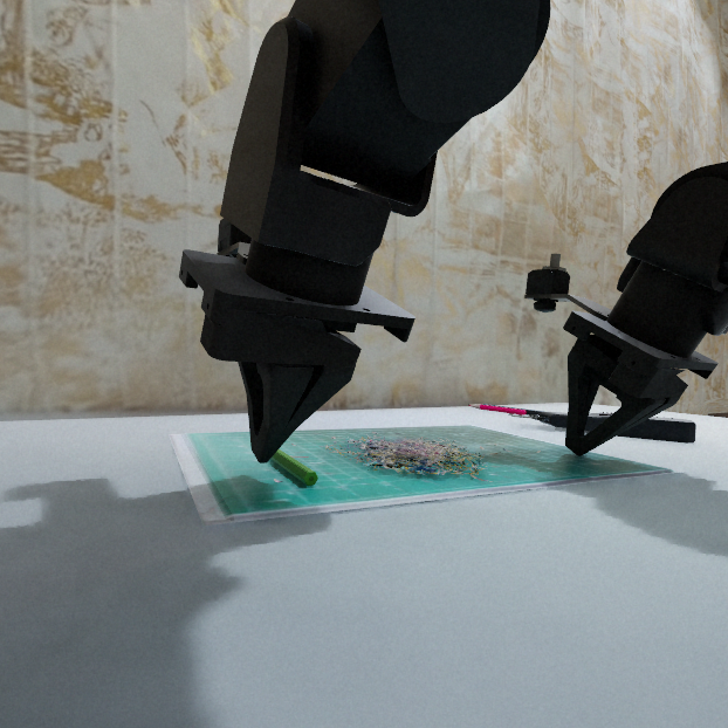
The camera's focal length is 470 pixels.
Estimate the distance from the camera to the green pencil seen at 307,476. Answer: 244 mm
Estimate the distance from the camera to pixel 226,481. Answer: 248 mm
Estimate the distance from the camera to pixel 281,382. Answer: 209 mm
Estimate the distance from the camera to pixel 668,282. Answer: 291 mm
Estimate the distance from the camera to pixel 625,272. Answer: 325 mm
